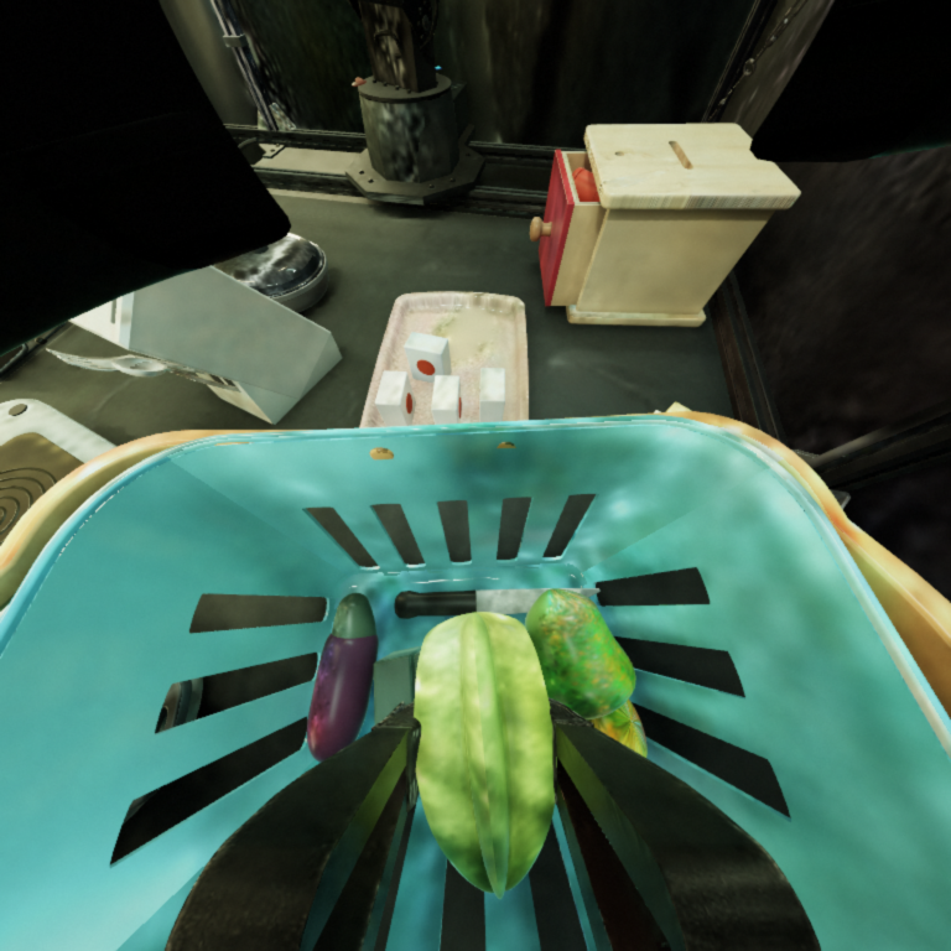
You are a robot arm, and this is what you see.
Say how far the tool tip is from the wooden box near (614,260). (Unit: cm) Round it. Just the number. 36
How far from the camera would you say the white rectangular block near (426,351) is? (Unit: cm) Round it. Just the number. 24
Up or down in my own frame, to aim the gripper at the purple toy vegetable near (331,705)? down
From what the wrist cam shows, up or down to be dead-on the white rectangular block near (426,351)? up
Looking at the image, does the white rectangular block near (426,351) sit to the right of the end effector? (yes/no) No
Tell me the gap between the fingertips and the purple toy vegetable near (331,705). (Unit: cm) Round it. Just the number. 9
